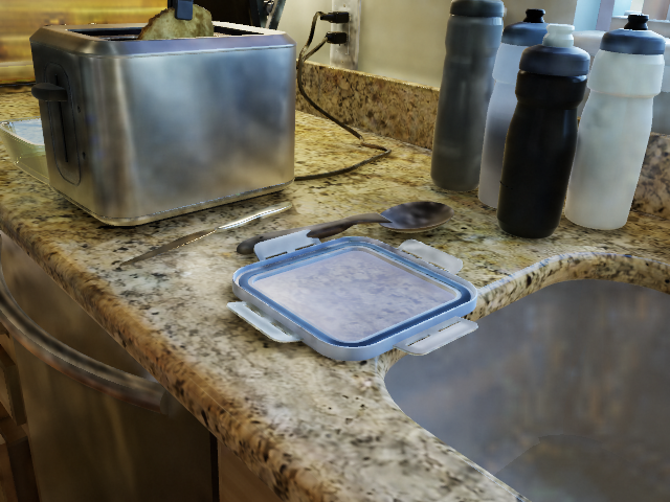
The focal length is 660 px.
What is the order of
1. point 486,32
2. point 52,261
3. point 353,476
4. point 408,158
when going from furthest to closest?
point 408,158
point 486,32
point 52,261
point 353,476

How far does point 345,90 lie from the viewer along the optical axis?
3.907ft

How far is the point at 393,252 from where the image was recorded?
2.183ft

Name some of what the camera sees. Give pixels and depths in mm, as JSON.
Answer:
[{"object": "white bottle", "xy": [604, 150], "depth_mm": 728}, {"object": "clear lid", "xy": [343, 291], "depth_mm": 590}, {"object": "black water bottle", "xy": [523, 173], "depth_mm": 699}, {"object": "dinner knife", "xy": [273, 211], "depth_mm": 758}, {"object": "silver toaster", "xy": [112, 145], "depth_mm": 649}, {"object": "power cord", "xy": [374, 158], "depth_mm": 990}]

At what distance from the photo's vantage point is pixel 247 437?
41.6cm

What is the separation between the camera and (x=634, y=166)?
735 mm

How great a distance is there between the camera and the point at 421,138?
1.083 m

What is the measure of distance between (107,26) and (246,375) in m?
0.494

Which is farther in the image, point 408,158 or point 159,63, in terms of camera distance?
point 408,158

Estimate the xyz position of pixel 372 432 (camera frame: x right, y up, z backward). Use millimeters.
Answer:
(24, -116, -420)

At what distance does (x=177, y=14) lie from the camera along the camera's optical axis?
0.702 metres

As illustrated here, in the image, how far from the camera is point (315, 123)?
1.212 m

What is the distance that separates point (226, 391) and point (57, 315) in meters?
0.450

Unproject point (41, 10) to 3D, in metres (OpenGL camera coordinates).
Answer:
(-0.618, 0.505, -1.378)

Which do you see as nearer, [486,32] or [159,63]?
[159,63]

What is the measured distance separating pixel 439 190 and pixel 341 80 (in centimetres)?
40.9

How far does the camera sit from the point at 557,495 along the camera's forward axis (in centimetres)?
71.5

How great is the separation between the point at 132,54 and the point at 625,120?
0.518 meters
